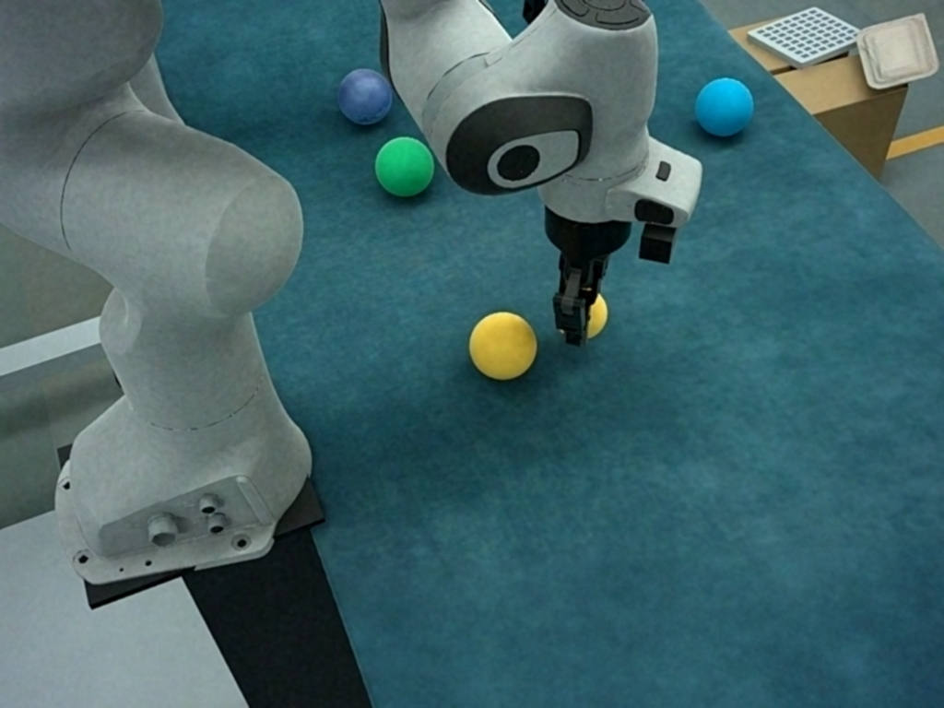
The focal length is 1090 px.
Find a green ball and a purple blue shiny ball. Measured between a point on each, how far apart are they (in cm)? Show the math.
Green ball: at (415, 172), depth ≈ 115.7 cm
Purple blue shiny ball: at (359, 87), depth ≈ 123.5 cm
Gap in the image plane ≈ 12.9 cm
Depth gap = 123.5 - 115.7 = 7.8 cm
Distance = sqrt(gap in the image plane^2 + depth gap^2) = sqrt(12.9^2 + 7.8^2) = 15.1 cm
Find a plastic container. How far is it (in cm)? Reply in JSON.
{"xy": [902, 58], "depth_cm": 199.9}
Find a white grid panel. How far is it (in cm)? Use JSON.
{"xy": [820, 42], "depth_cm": 209.2}
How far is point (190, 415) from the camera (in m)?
0.818
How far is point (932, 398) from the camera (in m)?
0.993
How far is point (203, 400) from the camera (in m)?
0.809
